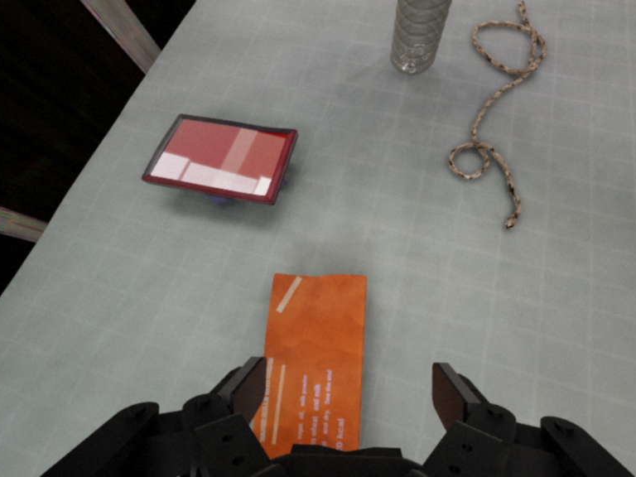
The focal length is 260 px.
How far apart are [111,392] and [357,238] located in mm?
284

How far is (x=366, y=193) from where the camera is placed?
301 mm

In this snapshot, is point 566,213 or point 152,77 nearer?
point 566,213

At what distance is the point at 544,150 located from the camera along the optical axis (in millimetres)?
281

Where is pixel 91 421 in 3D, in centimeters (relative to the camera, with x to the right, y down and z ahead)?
(-20.8, 17.2, 27.6)

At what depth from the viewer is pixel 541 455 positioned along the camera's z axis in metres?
0.071

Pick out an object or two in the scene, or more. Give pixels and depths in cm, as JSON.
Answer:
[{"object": "clear plastic water bottle", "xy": [415, 42], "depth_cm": 29.2}, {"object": "curled beige rope", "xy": [481, 151], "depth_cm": 28.8}]

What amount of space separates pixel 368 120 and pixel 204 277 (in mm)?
271

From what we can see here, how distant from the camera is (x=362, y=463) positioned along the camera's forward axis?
0.067m

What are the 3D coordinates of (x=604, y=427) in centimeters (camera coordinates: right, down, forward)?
(25.4, 16.6, 19.9)

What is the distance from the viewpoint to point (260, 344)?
0.887 ft

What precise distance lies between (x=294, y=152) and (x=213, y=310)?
8.00 inches

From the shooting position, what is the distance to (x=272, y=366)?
0.216m

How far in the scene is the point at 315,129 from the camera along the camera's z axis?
337mm

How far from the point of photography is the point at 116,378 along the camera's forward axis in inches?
11.18

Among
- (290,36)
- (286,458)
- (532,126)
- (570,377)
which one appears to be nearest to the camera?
(286,458)

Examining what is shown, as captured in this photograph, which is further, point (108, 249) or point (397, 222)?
point (108, 249)

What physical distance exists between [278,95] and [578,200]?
38.9cm
